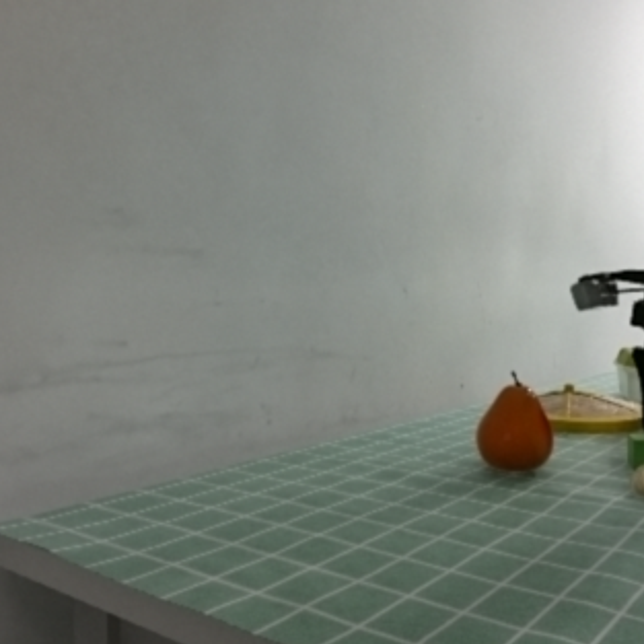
**Question:** Estimate the distance that separates the orange red pear at x=509, y=422 and pixel x=75, y=99. Roughly is fine.
**Answer:** 48 centimeters

**Question:** Find which of pixel x=552, y=278 and the orange red pear at x=509, y=422 lies farther from the camera.
**Answer:** Pixel x=552, y=278

**Question:** Pixel x=291, y=597 is how far from the camera? Roughly is fine.
**Answer:** 45 centimeters

